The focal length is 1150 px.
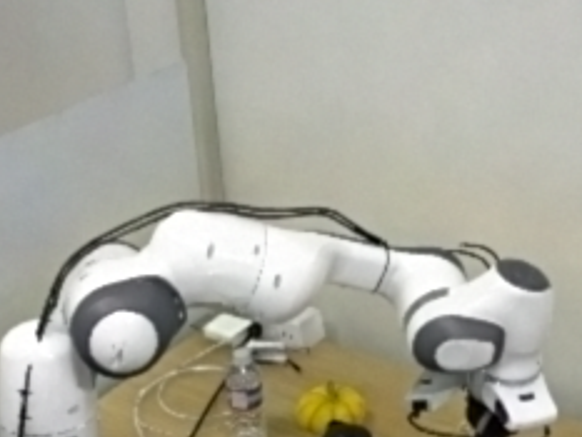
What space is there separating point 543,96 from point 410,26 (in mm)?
266

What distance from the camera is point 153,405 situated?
2.172 m

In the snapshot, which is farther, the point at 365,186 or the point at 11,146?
the point at 365,186

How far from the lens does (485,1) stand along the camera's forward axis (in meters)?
1.887

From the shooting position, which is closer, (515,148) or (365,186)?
(515,148)

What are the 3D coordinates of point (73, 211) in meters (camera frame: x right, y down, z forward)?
(-0.387, -0.013, 2.083)

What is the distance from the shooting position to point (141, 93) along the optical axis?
2159 millimetres

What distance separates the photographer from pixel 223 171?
2.398 meters

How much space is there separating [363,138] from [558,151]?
1.289ft

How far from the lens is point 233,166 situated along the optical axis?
237.5cm

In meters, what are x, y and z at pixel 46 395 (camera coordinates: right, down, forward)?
(-0.261, 0.190, 1.237)

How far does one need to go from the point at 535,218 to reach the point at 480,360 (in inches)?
27.53

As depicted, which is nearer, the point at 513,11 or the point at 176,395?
the point at 513,11

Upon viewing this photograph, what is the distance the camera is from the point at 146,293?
1.190 meters

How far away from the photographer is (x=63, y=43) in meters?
2.542

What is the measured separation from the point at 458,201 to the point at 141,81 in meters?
0.624

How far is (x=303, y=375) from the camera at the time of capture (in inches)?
87.83
